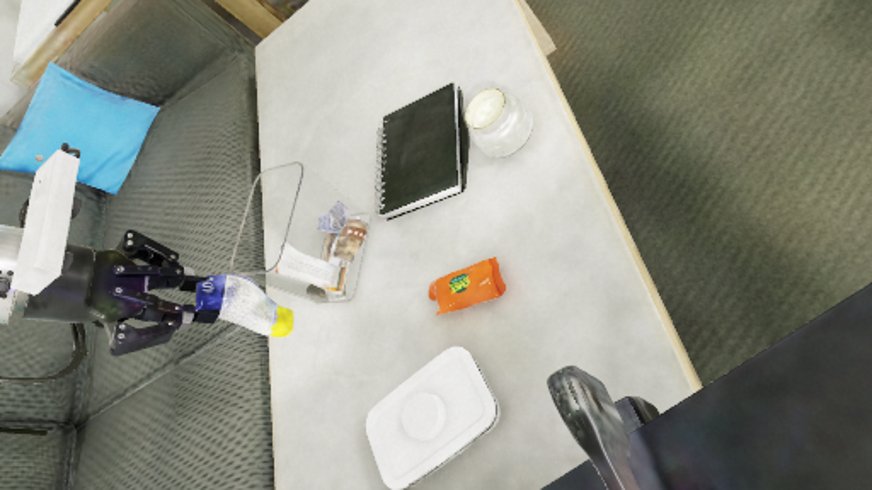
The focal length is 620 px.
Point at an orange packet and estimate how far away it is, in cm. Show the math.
Location: (470, 283)
Edge pixels: (459, 269), (472, 306)
Size in pixels = √((472 - 459)² + (306 - 269)²) = 39 px
Physical size ≈ 4.8 cm
Depth = focal length × physical size / size in pixels = 620 × 4.8 / 39 = 76.3 cm
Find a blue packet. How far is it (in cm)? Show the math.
Location: (261, 310)
Edge pixels: (195, 284), (294, 320)
Size in pixels = √((294 - 195)² + (320 - 284)²) = 105 px
Physical size ≈ 11.3 cm
Depth = focal length × physical size / size in pixels = 620 × 11.3 / 105 = 66.7 cm
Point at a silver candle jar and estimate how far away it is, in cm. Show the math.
Location: (510, 118)
Edge pixels: (473, 97), (522, 146)
Size in pixels = √((522 - 473)² + (146 - 97)²) = 69 px
Physical size ≈ 9.1 cm
Depth = focal length × physical size / size in pixels = 620 × 9.1 / 69 = 81.8 cm
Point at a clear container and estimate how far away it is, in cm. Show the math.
Location: (321, 273)
Edge pixels: (243, 213), (365, 249)
Size in pixels = √((365 - 243)² + (249 - 213)²) = 127 px
Physical size ≈ 17.7 cm
Depth = focal length × physical size / size in pixels = 620 × 17.7 / 127 = 86.4 cm
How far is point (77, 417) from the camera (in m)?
1.284
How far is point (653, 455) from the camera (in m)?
0.296
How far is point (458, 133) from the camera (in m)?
0.878
